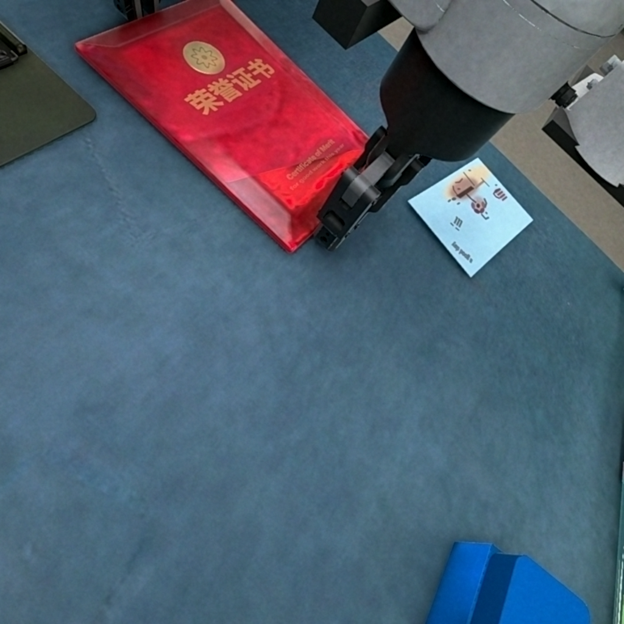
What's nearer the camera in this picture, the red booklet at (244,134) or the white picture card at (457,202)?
The red booklet

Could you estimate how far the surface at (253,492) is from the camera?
About 11 in

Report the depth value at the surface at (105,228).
About 12 in

